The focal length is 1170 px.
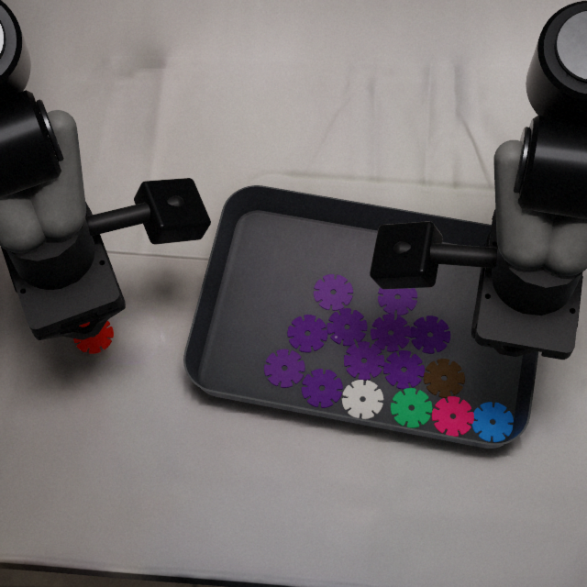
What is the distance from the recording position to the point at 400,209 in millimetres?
952

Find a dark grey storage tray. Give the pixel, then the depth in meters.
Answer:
(244,323), 0.950 meters

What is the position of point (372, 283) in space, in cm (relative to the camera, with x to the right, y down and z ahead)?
(6.5, -0.8, 96.2)

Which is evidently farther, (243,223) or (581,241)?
(243,223)

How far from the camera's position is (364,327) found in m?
0.943

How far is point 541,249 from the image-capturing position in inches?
28.63

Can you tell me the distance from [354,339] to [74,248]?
0.268 m

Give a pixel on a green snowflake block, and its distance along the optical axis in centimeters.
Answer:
(402,404), 91.5 centimeters

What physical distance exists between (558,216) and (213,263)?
316 mm

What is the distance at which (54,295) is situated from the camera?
79.7 cm

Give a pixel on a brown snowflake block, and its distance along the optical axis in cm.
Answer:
[436,381], 92.3 cm

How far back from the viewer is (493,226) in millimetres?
808

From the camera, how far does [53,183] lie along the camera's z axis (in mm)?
739

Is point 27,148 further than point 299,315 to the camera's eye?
No

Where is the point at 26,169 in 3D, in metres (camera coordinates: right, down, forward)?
(-0.164, -0.076, 0.715)

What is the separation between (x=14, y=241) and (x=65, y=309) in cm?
6.8

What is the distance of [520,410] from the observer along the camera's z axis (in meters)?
0.898

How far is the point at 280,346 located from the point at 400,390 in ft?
0.337

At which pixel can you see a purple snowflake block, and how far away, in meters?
[430, 326], 0.943 meters

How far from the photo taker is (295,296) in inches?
37.74

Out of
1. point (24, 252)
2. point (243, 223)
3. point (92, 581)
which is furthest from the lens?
point (92, 581)
